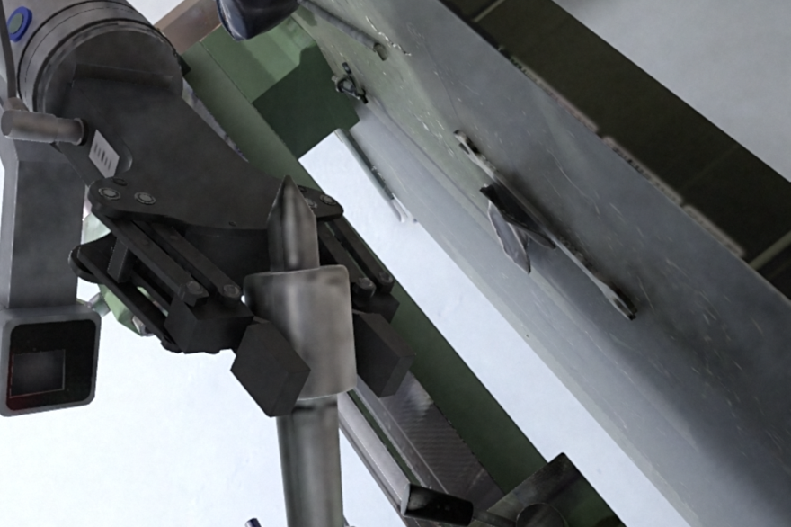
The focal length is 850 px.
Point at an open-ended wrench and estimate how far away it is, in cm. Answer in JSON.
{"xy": [614, 294], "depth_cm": 43.9}
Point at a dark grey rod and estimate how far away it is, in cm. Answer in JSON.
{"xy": [356, 33], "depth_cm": 55.5}
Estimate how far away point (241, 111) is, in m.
0.78
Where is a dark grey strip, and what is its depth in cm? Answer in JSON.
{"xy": [520, 235], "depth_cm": 53.4}
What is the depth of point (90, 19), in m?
0.30
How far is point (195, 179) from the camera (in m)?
0.26
